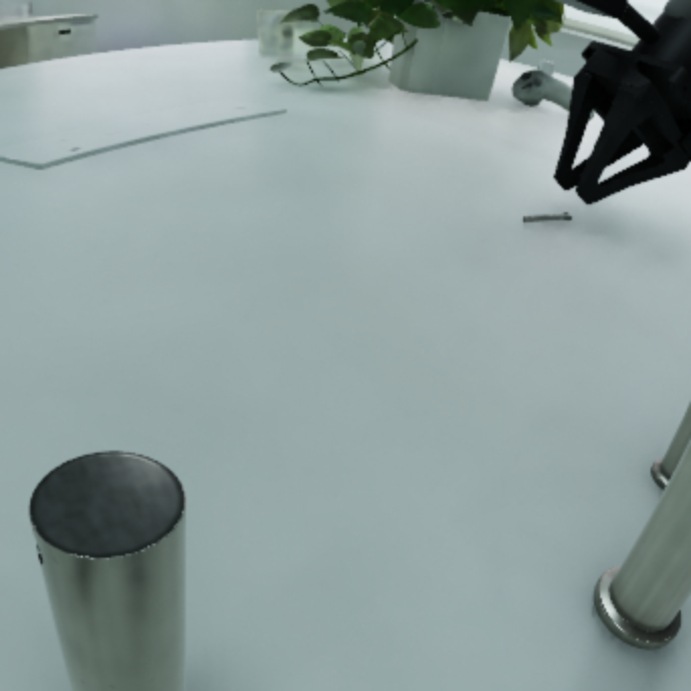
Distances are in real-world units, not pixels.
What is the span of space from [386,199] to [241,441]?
26.6cm

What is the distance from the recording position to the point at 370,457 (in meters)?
0.197

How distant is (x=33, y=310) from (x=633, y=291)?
303mm

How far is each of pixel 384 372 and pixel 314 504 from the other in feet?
0.245

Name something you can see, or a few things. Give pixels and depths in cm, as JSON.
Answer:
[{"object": "wide silver metal pin", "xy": [114, 570], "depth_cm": 7.0}]

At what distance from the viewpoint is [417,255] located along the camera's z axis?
34.4 cm

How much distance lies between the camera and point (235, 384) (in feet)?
0.720

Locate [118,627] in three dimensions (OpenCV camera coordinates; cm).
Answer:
(-2.8, 3.5, 7.6)

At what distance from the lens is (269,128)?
57.6 cm

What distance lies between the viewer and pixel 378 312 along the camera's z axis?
0.921ft

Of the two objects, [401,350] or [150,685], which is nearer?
[150,685]

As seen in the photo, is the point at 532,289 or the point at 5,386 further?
the point at 532,289

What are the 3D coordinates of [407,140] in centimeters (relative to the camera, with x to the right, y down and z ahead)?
(6.0, -18.4, 59.8)

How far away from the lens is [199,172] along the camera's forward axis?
17.01 inches

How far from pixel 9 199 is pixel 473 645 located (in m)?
0.356

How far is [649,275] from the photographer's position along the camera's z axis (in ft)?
1.280

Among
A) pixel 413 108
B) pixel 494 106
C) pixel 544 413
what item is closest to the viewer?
pixel 544 413

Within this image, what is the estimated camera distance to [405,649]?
0.139 m
